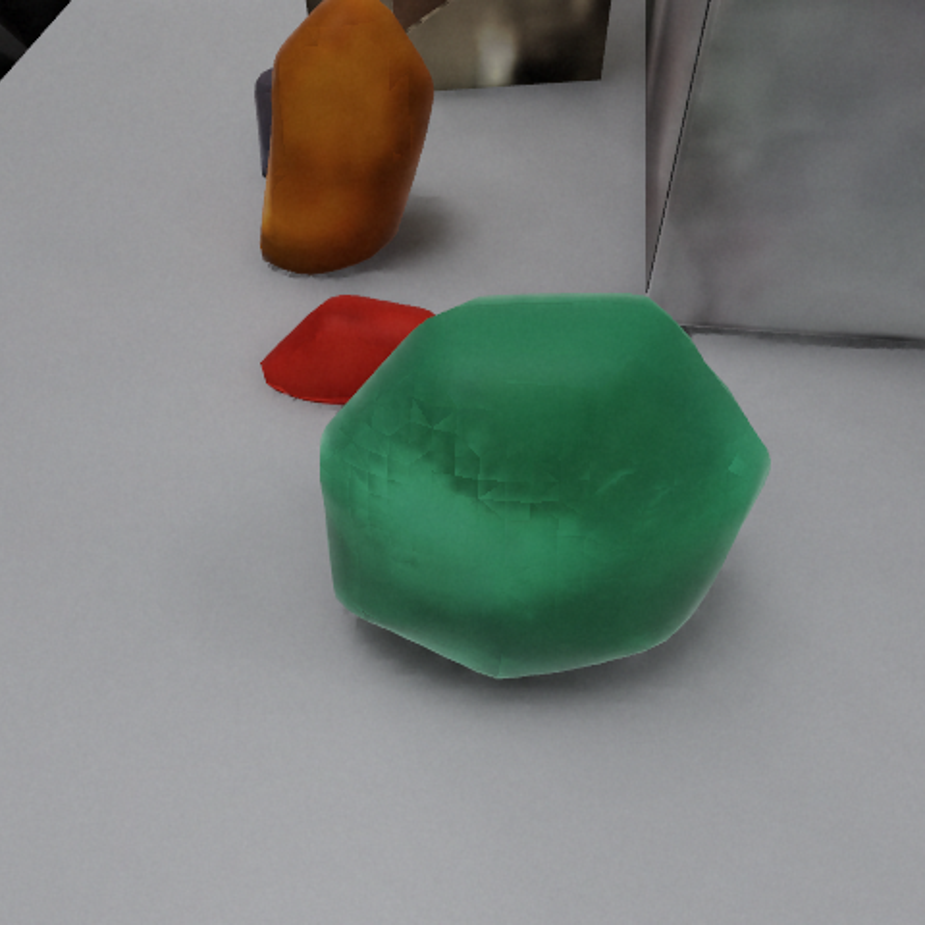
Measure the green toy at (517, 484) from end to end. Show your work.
Real size ≈ 8.1 cm
Edge pixels: (323, 507), (768, 456)
Size in pixels = √((768 - 323)² + (507 - 456)²) = 448 px
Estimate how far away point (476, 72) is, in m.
0.374
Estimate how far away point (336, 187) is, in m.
0.261
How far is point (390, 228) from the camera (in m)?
0.284
